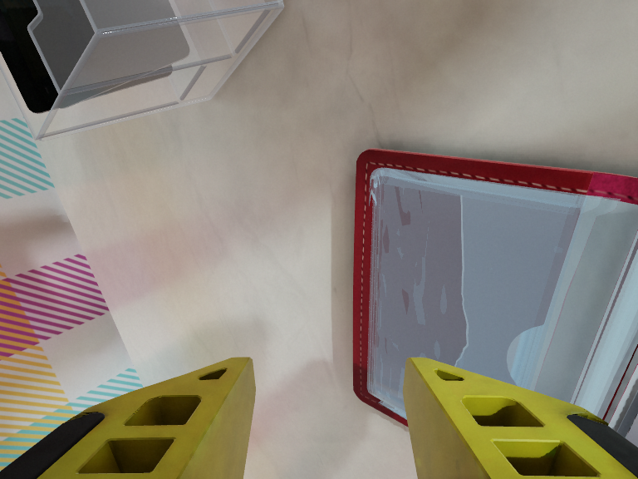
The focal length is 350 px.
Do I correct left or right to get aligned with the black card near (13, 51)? left
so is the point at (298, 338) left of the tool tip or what Yes.
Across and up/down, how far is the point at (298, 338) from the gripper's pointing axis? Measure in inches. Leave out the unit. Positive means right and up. -0.6, -2.0
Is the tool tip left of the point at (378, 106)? Yes.
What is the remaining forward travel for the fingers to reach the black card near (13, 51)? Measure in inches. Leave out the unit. 2.9
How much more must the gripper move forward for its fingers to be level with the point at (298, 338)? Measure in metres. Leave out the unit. 0.072
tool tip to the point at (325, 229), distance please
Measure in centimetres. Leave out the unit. 6.1
